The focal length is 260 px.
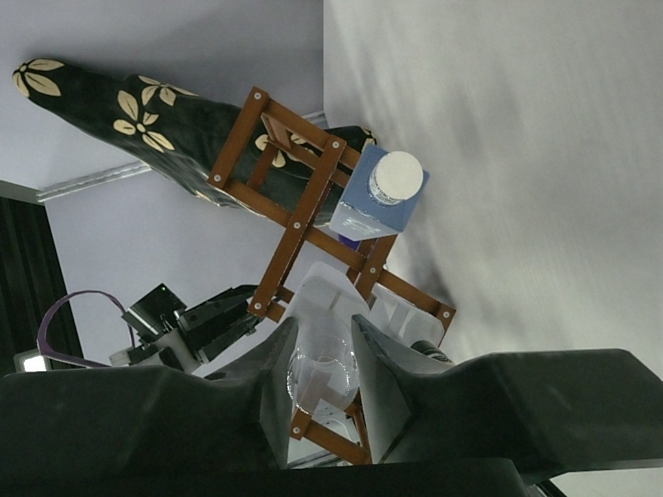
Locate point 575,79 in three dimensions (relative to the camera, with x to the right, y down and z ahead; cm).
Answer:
(11.4, -7.9, 12.2)

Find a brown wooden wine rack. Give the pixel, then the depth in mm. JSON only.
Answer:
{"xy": [372, 271], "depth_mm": 309}

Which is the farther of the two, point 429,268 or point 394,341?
point 429,268

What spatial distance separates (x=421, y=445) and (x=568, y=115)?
0.163 metres

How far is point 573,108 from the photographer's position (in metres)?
0.126

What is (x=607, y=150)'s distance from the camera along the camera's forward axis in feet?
0.387

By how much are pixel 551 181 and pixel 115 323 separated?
42.05 inches

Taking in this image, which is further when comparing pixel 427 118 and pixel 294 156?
pixel 294 156

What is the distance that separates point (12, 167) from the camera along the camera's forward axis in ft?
2.271

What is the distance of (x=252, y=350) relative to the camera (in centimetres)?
9.3

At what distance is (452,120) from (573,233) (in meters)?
0.127

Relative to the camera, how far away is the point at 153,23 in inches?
17.90

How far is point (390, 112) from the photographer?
13.12 inches

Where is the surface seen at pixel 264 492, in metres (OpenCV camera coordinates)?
(-0.006, 0.022, 0.024)

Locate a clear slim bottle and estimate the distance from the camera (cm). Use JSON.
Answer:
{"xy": [333, 308], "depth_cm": 15.6}

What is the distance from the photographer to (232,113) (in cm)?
47.0

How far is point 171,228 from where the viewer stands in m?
0.829

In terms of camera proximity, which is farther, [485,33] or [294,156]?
[294,156]

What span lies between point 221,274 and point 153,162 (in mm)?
359
